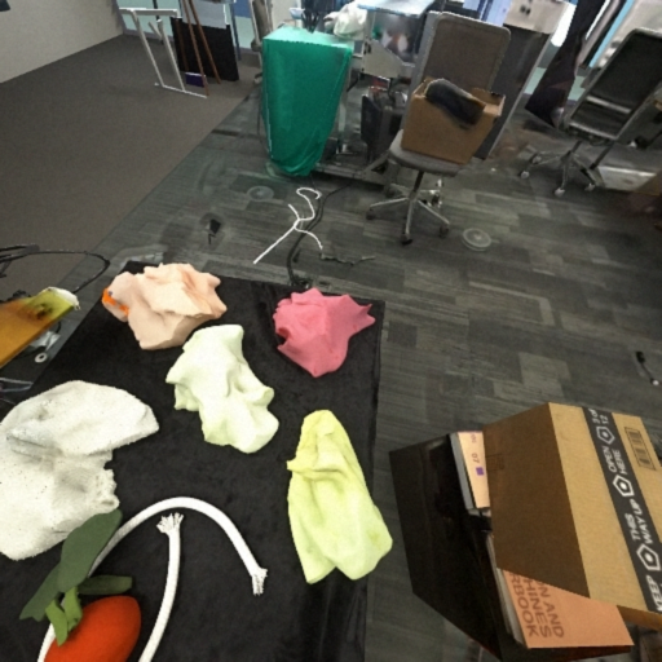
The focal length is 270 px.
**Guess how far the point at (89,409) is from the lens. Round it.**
16 in

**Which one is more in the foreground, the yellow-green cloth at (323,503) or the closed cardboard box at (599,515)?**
The yellow-green cloth

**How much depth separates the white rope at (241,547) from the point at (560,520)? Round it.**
6 in

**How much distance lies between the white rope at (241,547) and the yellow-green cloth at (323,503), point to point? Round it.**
5 in

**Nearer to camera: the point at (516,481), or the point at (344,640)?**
The point at (344,640)

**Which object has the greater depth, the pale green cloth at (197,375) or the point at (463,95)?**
The point at (463,95)

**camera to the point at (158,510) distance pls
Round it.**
15 in

